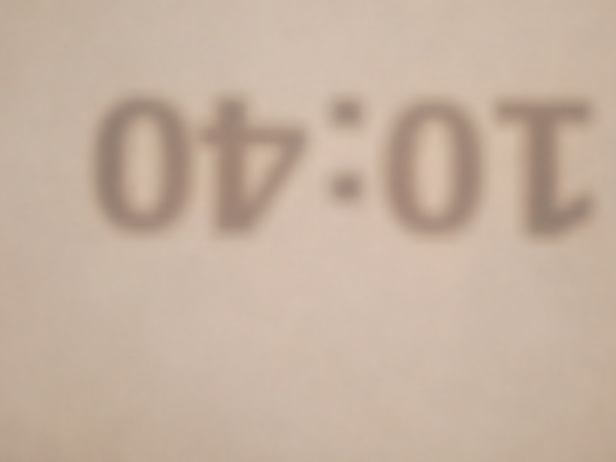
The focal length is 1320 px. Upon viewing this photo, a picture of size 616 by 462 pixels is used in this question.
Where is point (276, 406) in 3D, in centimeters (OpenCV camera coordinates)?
(-0.2, 1.3, 9.7)

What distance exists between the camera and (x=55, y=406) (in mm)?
97

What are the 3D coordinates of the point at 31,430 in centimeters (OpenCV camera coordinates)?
(-2.0, 1.5, 9.7)

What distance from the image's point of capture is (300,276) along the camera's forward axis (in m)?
0.10

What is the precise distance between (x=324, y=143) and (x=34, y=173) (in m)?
0.02

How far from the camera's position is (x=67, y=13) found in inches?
3.92

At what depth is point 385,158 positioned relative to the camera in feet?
0.32

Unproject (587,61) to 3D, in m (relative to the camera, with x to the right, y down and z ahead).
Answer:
(0.021, -0.013, 0.098)

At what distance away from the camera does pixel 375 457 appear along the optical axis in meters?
0.10

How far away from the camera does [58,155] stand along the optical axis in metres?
0.10

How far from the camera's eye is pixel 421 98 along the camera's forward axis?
9.8 cm

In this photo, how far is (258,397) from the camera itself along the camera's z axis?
9.7 centimetres

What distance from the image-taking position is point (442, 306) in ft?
0.32
